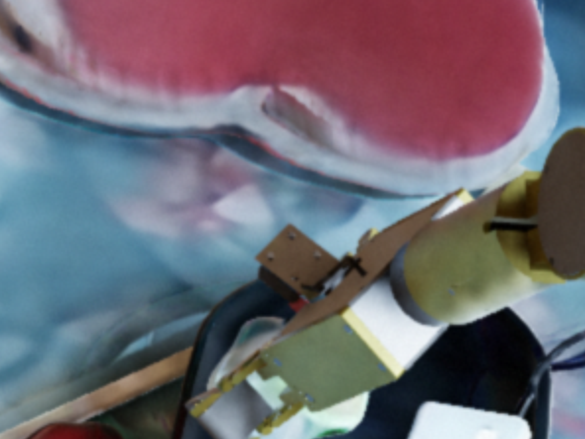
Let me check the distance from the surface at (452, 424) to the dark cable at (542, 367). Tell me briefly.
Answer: About 0.06 m apart.
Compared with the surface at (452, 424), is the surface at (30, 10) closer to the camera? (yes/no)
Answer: no
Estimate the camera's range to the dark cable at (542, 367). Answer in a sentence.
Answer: I'd say 1.47 m.
